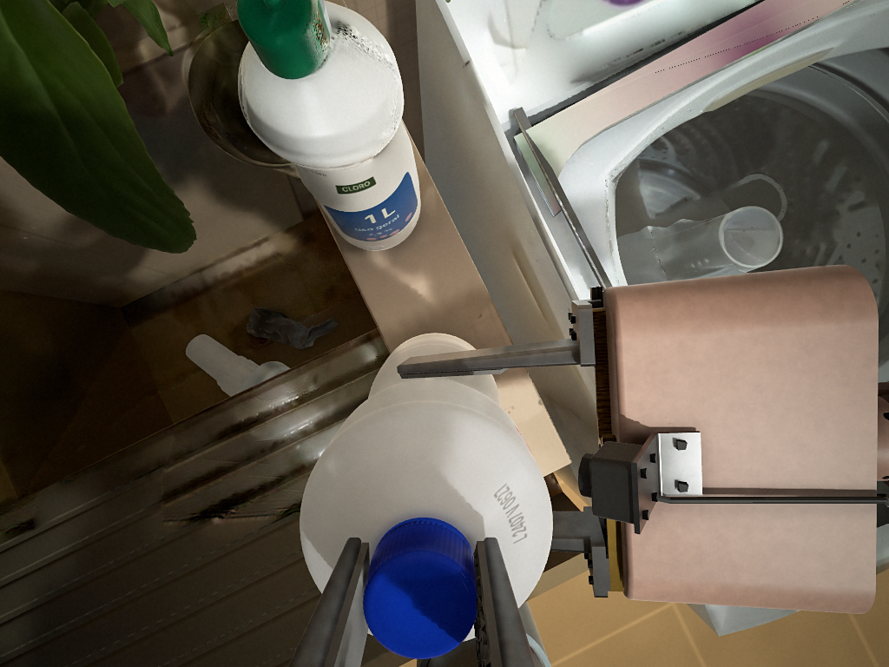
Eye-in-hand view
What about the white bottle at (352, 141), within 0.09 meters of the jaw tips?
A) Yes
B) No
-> B
